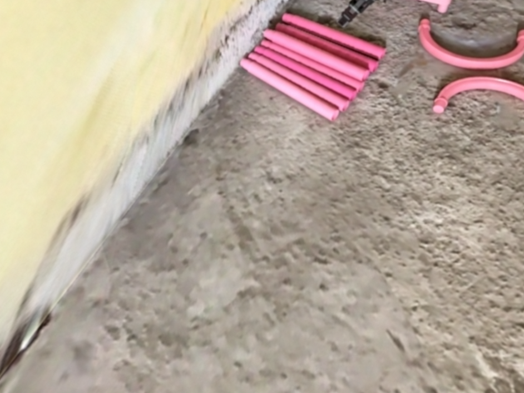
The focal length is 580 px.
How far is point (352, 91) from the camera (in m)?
1.180
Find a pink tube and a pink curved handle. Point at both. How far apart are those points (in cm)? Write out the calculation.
Pink tube: pixel (352, 43), depth ≈ 127.0 cm
Pink curved handle: pixel (523, 36), depth ≈ 122.3 cm
Offset in the image plane ≈ 34.5 cm
Depth offset = 127.0 - 122.3 = 4.7 cm
Straight-line distance = sqrt(offset in the image plane^2 + depth offset^2) = sqrt(34.5^2 + 4.7^2) = 34.8 cm
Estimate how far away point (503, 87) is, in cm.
115.9
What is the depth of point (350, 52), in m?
1.246
